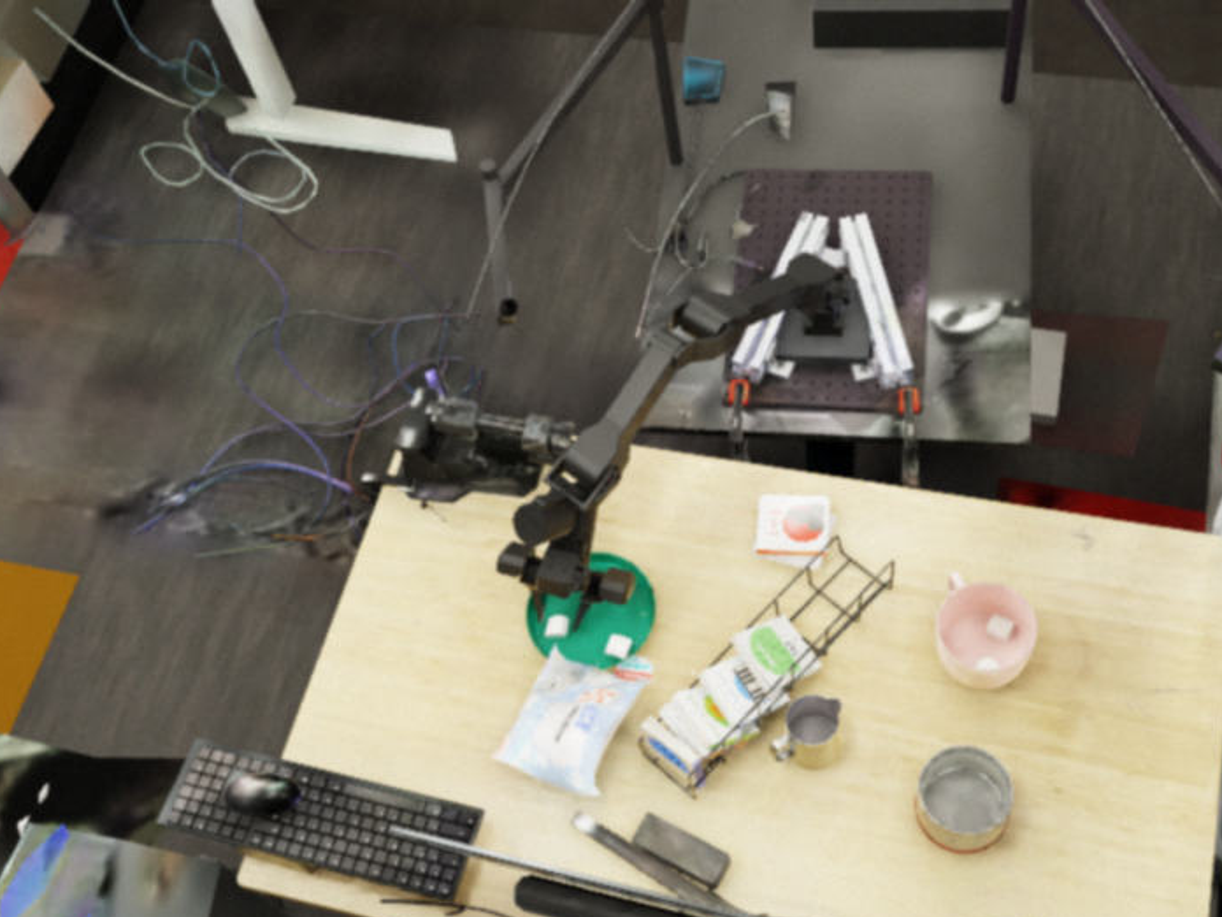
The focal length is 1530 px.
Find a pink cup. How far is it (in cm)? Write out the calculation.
Location: (968, 640)
Edge pixels: (969, 686), (998, 584)
Apparent size = √((998 - 969)² + (686 - 584)²) = 106 px
Physical size ≈ 13.9 cm
Distance = focal length × physical size / apparent size = 1530 × 13.9 / 106 = 200.6 cm
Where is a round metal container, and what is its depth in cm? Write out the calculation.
Location: (968, 791)
Edge pixels: (963, 744), (963, 853)
Apparent size = 853 - 744 = 109 px
Physical size ≈ 13.5 cm
Distance = focal length × physical size / apparent size = 1530 × 13.5 / 109 = 189.5 cm
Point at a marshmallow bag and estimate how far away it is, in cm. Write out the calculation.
Location: (555, 728)
Edge pixels: (526, 700), (610, 736)
Apparent size = √((610 - 526)² + (736 - 700)²) = 91 px
Physical size ≈ 12.5 cm
Distance = focal length × physical size / apparent size = 1530 × 12.5 / 91 = 210.2 cm
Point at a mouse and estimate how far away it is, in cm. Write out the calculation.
Location: (273, 803)
Edge pixels: (223, 795), (301, 795)
Apparent size = 301 - 223 = 78 px
Physical size ≈ 10.3 cm
Distance = focal length × physical size / apparent size = 1530 × 10.3 / 78 = 202.0 cm
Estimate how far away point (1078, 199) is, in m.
3.292
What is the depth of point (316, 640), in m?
3.066
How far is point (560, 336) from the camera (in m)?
3.333
